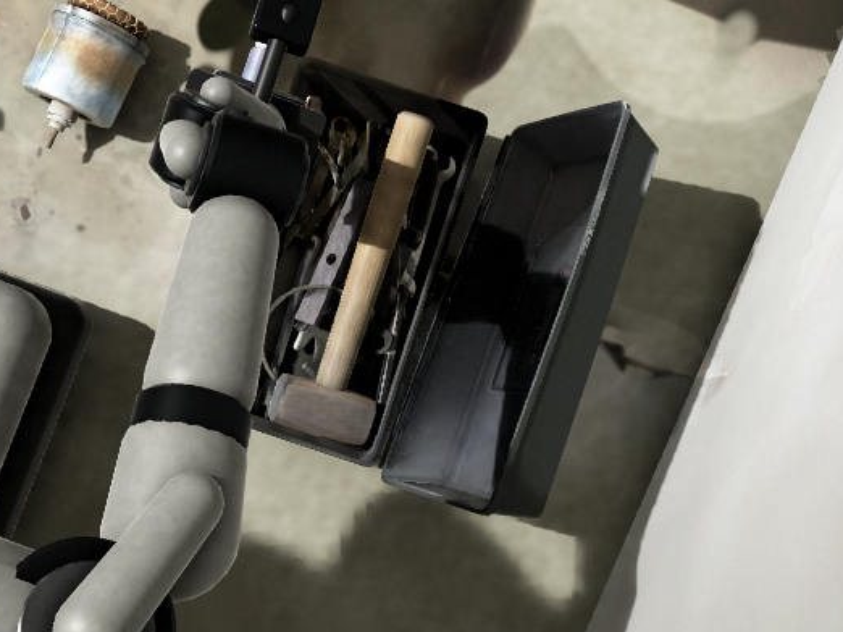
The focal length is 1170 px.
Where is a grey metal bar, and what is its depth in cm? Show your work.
Location: (343, 240)
Edges: (323, 284), (368, 181)
Apparent span = √((368 − 323)² + (284 − 181)²) = 112 px
Physical span ≈ 10.4 cm
Distance = focal length × physical span ÷ apparent span = 1170 × 10.4 ÷ 112 = 108.6 cm
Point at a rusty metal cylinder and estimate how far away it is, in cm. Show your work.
Location: (91, 52)
Edges: (50, 127), (115, 5)
Apparent span = √((115 − 50)² + (127 − 5)²) = 138 px
Physical span ≈ 12.7 cm
Distance = focal length × physical span ÷ apparent span = 1170 × 12.7 ÷ 138 = 107.7 cm
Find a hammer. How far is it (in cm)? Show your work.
Location: (289, 404)
Edges: (314, 434), (420, 115)
Apparent span = √((420 − 314)² + (434 − 115)²) = 336 px
Physical span ≈ 29.6 cm
Distance = focal length × physical span ÷ apparent span = 1170 × 29.6 ÷ 336 = 103.1 cm
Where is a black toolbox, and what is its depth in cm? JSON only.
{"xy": [582, 176], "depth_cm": 101.2}
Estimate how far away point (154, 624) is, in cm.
55.1
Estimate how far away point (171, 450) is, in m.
0.588
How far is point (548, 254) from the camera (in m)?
1.009
